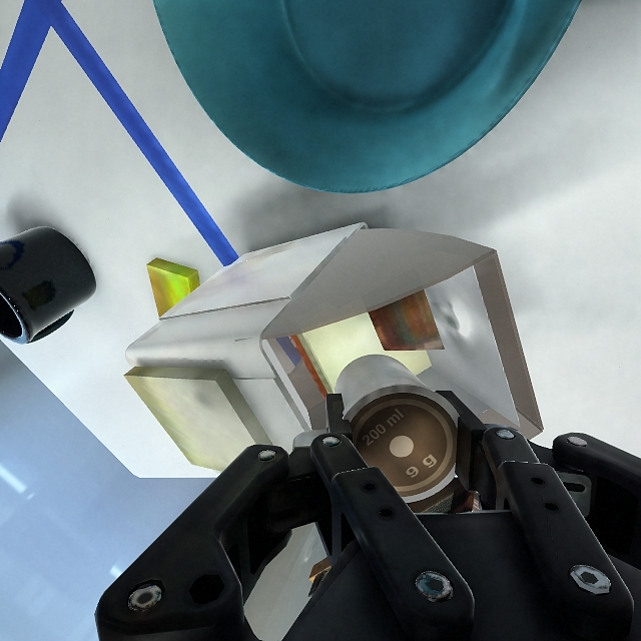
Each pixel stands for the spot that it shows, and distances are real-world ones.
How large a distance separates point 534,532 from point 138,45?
349 millimetres

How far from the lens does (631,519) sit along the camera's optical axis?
10.8 cm

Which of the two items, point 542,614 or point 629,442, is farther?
point 629,442

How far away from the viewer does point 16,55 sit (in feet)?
1.093

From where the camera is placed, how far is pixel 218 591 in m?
0.072

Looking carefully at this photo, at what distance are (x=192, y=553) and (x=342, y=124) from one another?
217 millimetres

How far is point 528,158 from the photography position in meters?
0.217

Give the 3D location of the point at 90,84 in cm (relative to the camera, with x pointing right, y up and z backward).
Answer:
(-18.0, 18.4, -31.7)

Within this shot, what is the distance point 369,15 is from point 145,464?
0.789m

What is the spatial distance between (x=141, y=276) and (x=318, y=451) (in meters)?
0.379

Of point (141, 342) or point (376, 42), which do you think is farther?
point (141, 342)

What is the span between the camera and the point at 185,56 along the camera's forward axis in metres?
0.201

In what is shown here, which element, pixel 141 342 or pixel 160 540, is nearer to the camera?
pixel 160 540

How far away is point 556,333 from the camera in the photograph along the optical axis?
26.5cm

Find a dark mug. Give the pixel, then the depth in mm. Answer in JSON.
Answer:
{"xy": [38, 292], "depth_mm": 412}

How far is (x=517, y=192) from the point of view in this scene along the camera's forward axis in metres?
0.229

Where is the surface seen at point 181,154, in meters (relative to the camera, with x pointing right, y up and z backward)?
(-0.108, 0.130, -0.317)

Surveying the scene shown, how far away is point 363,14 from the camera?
0.211 meters
